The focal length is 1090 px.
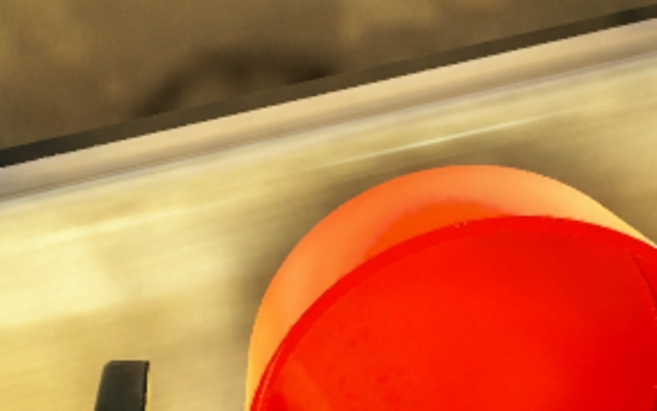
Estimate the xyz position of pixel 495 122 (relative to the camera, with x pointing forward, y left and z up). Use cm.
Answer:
(17.7, -2.6, 1.3)

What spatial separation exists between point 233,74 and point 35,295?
1.056ft

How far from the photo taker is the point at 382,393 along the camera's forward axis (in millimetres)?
184

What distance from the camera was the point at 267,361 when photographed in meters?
0.147

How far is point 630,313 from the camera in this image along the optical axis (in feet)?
0.601

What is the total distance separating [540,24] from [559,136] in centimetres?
32.9

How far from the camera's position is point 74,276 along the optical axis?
0.584 ft

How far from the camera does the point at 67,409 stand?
184mm

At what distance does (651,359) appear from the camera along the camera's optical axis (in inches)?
7.30

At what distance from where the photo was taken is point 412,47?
1.619ft

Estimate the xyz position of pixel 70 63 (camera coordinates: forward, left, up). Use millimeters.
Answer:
(486, 116, 64)

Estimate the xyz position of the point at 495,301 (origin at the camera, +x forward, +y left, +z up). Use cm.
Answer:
(18.1, -2.7, -1.6)

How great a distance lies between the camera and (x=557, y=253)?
0.589 feet

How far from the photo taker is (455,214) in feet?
0.482

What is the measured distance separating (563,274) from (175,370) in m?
0.066
